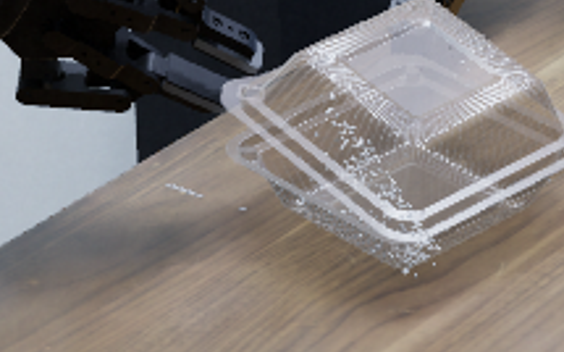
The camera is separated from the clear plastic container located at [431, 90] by 1.58 m.
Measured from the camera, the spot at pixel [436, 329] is 1.55 m away.
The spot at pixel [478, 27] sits 1.81 m from the camera.
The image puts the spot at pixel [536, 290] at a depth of 1.57 m.
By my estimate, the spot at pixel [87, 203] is 1.65 m from the camera.
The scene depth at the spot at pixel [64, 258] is 1.61 m.
